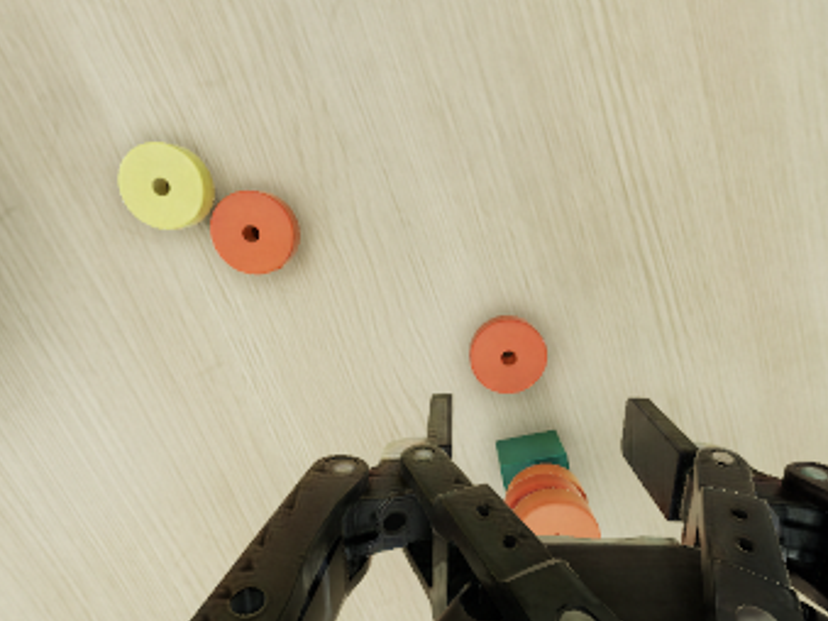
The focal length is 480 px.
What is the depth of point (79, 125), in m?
0.21
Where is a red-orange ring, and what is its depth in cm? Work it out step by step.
Position in the image: (531, 353)
Edges: (469, 354), (547, 354)
Size in the image = 547 - 469 = 78 px
True size ≈ 3.6 cm
Depth = focal length · true size / size in the image = 480 · 3.6 / 78 = 22.2 cm
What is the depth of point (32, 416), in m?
0.24
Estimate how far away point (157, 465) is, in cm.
24.7
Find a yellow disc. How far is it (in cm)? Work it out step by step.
Position in the image: (174, 204)
Edges: (166, 142), (166, 229)
Size in the image = 229 - 142 = 87 px
True size ≈ 3.6 cm
Depth = focal length · true size / size in the image = 480 · 3.6 / 87 = 19.9 cm
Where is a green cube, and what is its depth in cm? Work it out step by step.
Position in the image: (511, 451)
Edges: (498, 466), (566, 452)
Size in the image = √((566 - 498)² + (466 - 452)²) = 69 px
True size ≈ 3.2 cm
Depth = focal length · true size / size in the image = 480 · 3.2 / 69 = 22.3 cm
